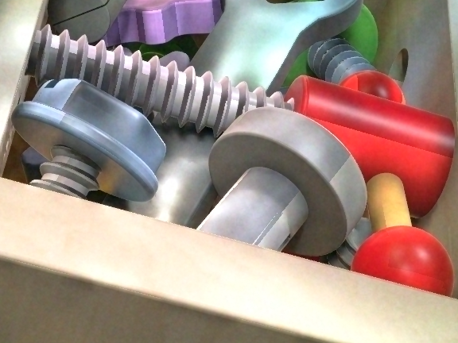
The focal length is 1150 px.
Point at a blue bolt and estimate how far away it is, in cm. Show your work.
Position in the image: (119, 155)
Endpoints: (11, 120), (162, 161)
Apparent size = sqrt((162 - 11)^2 + (161 - 120)^2) = 156 px
True size: about 3.2 cm
Depth = focal length * true size / apparent size = 1150 * 3.2 / 156 = 23.6 cm
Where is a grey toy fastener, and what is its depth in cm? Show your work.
Position in the image: (270, 167)
Endpoints: (208, 160), (366, 202)
Apparent size = sqrt((366 - 208)^2 + (202 - 160)^2) = 163 px
True size: about 3.4 cm
Depth = focal length * true size / apparent size = 1150 * 3.4 / 163 = 24.0 cm
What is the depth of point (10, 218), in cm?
13.5
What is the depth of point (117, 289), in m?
0.133
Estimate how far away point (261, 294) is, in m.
0.137
